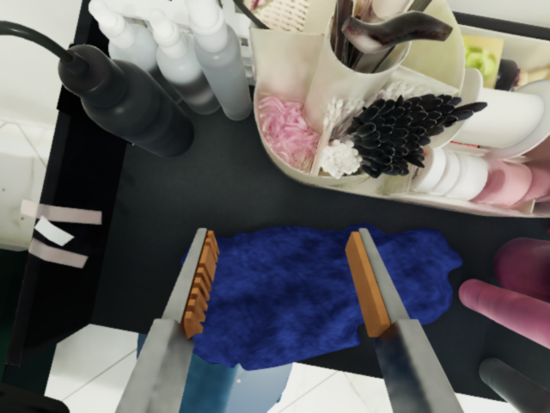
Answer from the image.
farther of the small pink bottle at pixel <512, 317> and the small grey bottle at pixel <505, 379>: the small grey bottle
depth reading for the black squeeze bottle at pixel <144, 123>: 0.174 meters
nearest to cam (the white cotton swabs at pixel <341, 156>|the point at <391, 2>): the point at <391, 2>
depth at the point at <448, 140>: 0.171 meters
the point at <471, 288> range from camera: 0.238 meters
range to the point at <375, 118>: 0.147 meters
depth reading for the point at <16, 355>: 0.183 meters
estimated 3D distance, the small grey bottle at pixel <505, 379> to the black squeeze bottle at pixel <144, 123>: 0.418 meters
